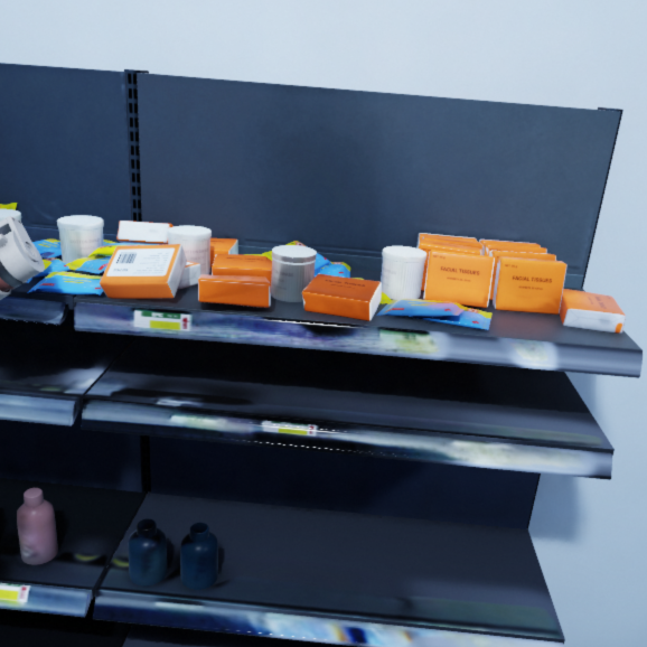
**Question:** Tell me the distance from the viewpoint to the upright tissue pack at [450, 271].
**Answer:** 111.5 centimetres.

**Question:** What is the Euclidean distance between the bottle at [40, 544] and the upright tissue pack at [450, 271]?
**Answer:** 93.9 centimetres.

**Question:** Say the depth of the bottle at [40, 544].
**Answer:** 127.4 centimetres.

